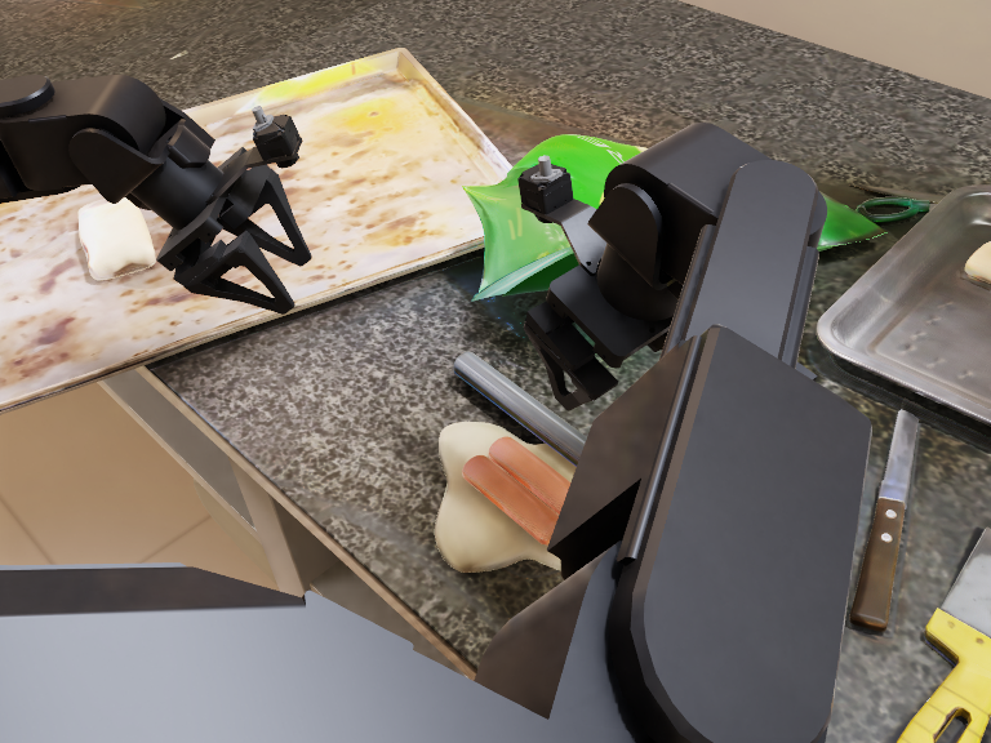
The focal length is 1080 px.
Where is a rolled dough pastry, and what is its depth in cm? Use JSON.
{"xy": [121, 232], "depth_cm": 110.8}
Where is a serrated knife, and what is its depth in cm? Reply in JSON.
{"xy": [878, 599], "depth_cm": 72.0}
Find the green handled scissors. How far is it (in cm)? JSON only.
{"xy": [900, 198], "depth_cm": 105.2}
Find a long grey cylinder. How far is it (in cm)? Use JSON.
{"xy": [490, 387], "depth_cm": 89.0}
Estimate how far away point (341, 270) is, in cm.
106.8
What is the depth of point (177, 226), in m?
0.817
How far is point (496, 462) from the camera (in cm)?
84.5
